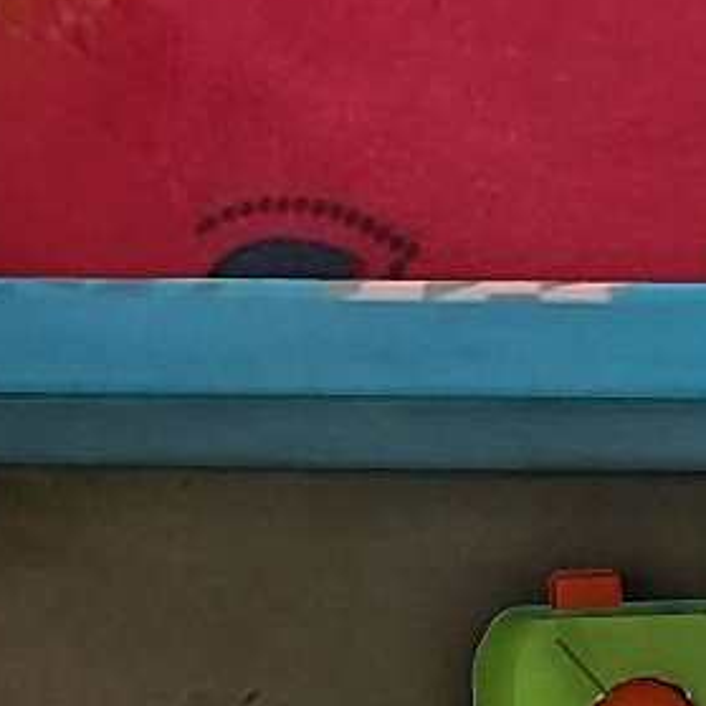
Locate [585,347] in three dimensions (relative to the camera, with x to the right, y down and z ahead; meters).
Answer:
(0.019, -0.001, 0.103)

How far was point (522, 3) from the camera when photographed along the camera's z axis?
0.163m

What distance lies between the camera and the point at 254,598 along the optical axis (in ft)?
0.508

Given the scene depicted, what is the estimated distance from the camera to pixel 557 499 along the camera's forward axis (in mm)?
152

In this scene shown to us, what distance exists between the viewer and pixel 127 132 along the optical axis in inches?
6.58

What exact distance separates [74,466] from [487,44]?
2.82 inches

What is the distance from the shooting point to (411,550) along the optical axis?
0.503 ft

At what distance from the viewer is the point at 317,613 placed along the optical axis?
0.154m

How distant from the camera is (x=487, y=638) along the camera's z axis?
137 millimetres

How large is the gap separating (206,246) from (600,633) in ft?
0.225

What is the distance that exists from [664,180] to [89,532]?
0.267ft

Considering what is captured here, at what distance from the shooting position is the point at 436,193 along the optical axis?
16.1 cm

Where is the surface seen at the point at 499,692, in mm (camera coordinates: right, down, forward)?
(15, 36, 132)

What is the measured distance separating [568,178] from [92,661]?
0.082 m

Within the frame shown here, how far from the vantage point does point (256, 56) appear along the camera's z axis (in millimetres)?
166

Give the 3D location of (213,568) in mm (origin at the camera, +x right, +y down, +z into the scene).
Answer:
(-17, 26, 156)

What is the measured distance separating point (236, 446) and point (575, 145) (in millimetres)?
57
